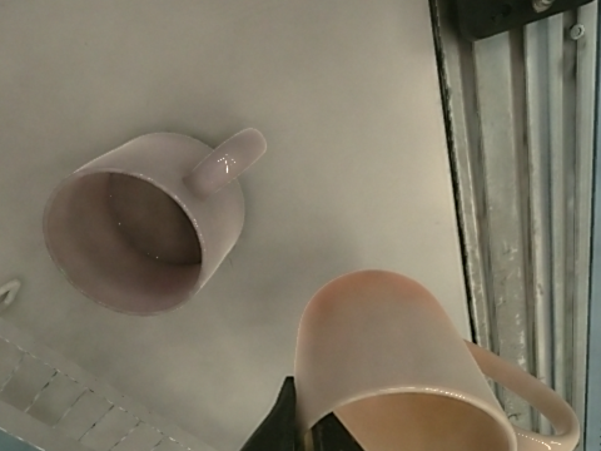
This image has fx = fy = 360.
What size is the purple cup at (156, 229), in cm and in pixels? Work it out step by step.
Actual span: about 11.3 cm
Edges: (151, 134), (161, 314)
Span in pixels = sqrt((161 - 151)^2 + (314 - 134)^2) = 180 px
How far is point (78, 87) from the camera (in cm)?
24.6
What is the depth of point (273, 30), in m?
0.23
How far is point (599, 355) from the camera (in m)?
0.31
